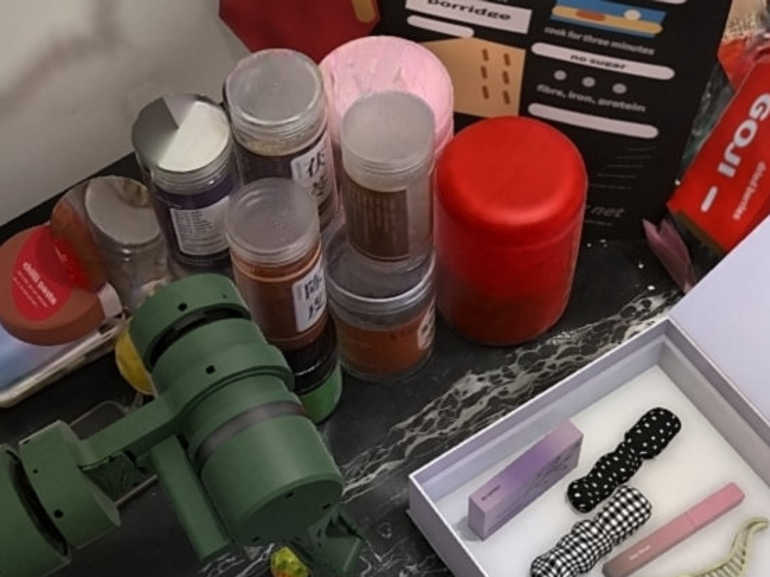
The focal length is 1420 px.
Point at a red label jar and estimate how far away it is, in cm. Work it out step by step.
Position in the image: (46, 302)
Edge pixels: (4, 243), (70, 341)
Apparent span = √((70 - 4)² + (341 - 243)²) = 118 px
Physical span ≈ 9.4 cm
Depth = focal length × physical span / apparent span = 1420 × 9.4 / 118 = 113.1 cm
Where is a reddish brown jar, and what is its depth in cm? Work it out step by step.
Position in the image: (284, 218)
Edge pixels: (233, 269), (322, 259)
Apparent span = √((322 - 233)² + (269 - 259)²) = 90 px
Physical span ≈ 5.8 cm
Depth = focal length × physical span / apparent span = 1420 × 5.8 / 90 = 91.5 cm
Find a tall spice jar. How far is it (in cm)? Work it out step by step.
Position in the image: (394, 157)
Edge pixels: (343, 177), (435, 177)
Apparent span = 435 - 343 = 92 px
Physical span ≈ 5.9 cm
Depth = focal length × physical span / apparent span = 1420 × 5.9 / 92 = 91.1 cm
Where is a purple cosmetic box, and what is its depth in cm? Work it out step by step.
Position in the image: (485, 510)
Edge pixels: (467, 526), (582, 433)
Apparent span = √((582 - 467)² + (526 - 433)²) = 148 px
Physical span ≈ 10.2 cm
Depth = focal length × physical span / apparent span = 1420 × 10.2 / 148 = 97.9 cm
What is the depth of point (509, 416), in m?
0.97
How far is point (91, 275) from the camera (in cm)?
102.0
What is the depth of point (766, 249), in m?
0.97
